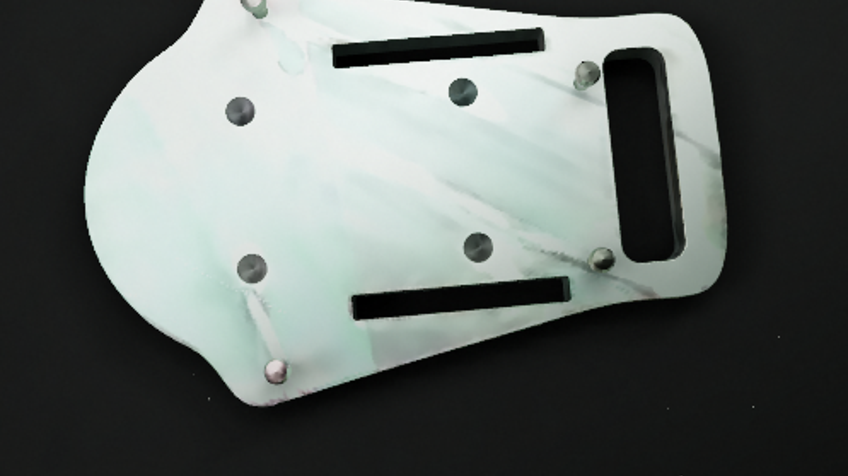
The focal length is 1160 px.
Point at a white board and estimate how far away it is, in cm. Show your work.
Pixel: (231, 210)
Endpoints: (89, 236), (709, 72)
Size in pixels = √((709 − 89)² + (236 − 72)²) = 641 px
True size ≈ 28.4 cm
Depth = focal length × true size ÷ size in pixels = 1160 × 28.4 ÷ 641 = 51.4 cm
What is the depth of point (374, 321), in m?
0.506
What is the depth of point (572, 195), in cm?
51.4
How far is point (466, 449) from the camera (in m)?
0.522
